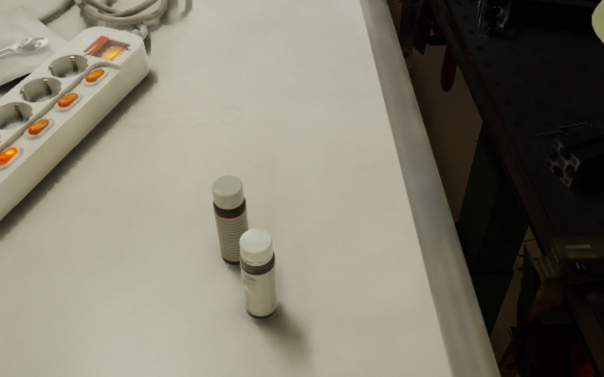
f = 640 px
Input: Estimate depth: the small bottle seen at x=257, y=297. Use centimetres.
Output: About 44 centimeters
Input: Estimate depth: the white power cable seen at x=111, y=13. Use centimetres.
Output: About 76 centimeters
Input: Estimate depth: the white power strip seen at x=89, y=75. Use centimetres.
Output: About 61 centimeters
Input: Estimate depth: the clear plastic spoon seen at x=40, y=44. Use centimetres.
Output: About 70 centimeters
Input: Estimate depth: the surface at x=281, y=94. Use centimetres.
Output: About 66 centimeters
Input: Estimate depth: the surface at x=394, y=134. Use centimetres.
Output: About 61 centimeters
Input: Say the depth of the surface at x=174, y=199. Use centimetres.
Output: About 55 centimeters
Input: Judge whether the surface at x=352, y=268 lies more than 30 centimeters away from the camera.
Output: Yes
